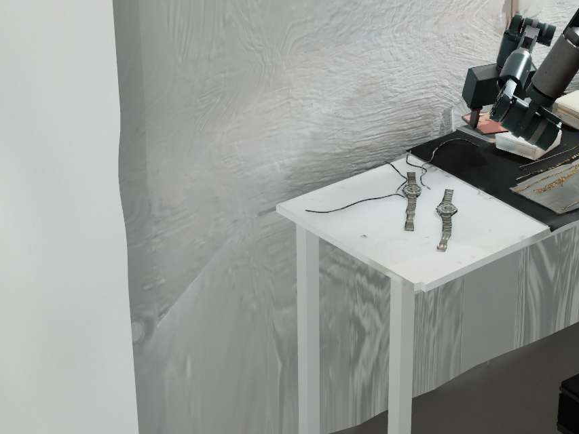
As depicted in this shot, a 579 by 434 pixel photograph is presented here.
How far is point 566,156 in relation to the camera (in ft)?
12.061

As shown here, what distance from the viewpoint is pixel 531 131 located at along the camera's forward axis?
3156 millimetres

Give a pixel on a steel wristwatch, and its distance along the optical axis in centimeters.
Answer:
(446, 215), 343.6 centimeters

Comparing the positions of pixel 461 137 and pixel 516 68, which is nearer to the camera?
pixel 516 68

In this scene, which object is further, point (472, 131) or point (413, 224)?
point (472, 131)

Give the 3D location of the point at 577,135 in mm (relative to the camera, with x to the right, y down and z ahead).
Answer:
(671, -189, 3770)

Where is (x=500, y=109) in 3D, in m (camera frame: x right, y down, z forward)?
(0.411, -0.210, 3.154)

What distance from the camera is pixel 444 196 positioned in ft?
11.528

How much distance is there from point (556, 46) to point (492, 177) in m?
0.566

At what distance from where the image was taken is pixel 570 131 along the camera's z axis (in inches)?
149.32

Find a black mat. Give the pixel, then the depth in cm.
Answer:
(476, 165), 364.7 cm

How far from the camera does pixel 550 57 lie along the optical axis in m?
3.095

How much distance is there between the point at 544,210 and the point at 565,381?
1.567ft

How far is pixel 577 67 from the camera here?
308.9 cm

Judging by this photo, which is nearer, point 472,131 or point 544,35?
point 544,35

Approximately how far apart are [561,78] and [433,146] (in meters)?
0.673

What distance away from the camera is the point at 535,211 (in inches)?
135.97

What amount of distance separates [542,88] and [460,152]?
60.7 cm

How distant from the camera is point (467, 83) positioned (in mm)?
3557
